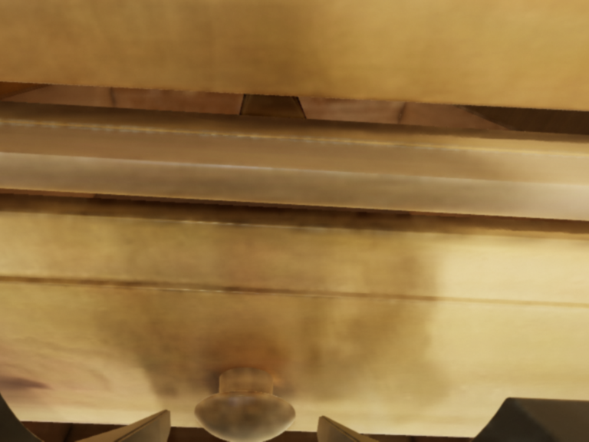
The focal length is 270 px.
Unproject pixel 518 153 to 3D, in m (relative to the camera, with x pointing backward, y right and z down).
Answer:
(-0.087, 0.062, -0.019)

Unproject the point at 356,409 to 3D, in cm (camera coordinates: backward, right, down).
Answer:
(-16.0, 3.3, 10.7)

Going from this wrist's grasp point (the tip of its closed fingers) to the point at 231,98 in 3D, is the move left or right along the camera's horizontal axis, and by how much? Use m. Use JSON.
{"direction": "left", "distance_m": 0.077}

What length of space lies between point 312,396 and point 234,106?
1.332ft

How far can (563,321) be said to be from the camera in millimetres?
119

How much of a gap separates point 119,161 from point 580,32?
104 mm

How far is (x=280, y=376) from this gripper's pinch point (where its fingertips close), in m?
0.028

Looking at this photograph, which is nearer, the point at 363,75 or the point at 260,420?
the point at 363,75

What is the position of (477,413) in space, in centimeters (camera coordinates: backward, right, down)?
(-17.2, 10.2, 11.0)

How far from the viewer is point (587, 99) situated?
0.261 ft

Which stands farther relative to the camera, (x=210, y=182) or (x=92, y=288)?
(x=92, y=288)

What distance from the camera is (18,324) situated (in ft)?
0.305

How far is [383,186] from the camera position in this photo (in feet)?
0.226

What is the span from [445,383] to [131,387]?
15.9 centimetres

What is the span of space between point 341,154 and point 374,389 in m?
0.130

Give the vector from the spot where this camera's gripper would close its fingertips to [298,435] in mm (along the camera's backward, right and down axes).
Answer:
(-241, 27, 193)

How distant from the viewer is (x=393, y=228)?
9.4cm

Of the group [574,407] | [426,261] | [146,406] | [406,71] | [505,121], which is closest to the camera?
[574,407]

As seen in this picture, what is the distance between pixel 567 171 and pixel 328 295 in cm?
7.2

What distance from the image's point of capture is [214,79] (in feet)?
0.208

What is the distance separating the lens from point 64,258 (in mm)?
81

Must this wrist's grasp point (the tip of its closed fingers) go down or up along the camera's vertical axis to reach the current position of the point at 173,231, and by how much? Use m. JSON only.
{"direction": "up", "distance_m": 0.094}

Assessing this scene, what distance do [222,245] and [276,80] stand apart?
0.168 ft

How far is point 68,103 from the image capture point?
11.46 inches

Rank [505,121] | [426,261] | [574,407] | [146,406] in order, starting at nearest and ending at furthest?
[574,407] → [426,261] → [146,406] → [505,121]

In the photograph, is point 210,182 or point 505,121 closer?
point 210,182

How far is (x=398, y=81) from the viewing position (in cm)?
7.0
